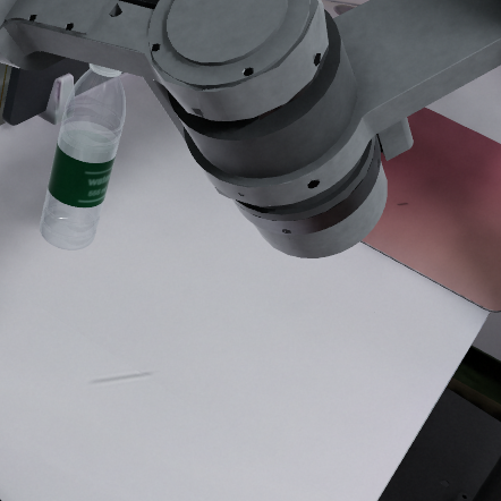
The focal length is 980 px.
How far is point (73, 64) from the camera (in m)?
1.231
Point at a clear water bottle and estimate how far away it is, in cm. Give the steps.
Position in the image: (76, 166)
Endpoints: (54, 153), (113, 167)
Size in the image = √((113 − 54)² + (167 − 153)²) = 61 px
Real size ≈ 6.0 cm
Distance = focal length × real size ÷ size in the image = 980 × 6.0 ÷ 61 = 96.4 cm
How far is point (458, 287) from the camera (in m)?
1.155
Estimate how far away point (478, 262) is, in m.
1.211
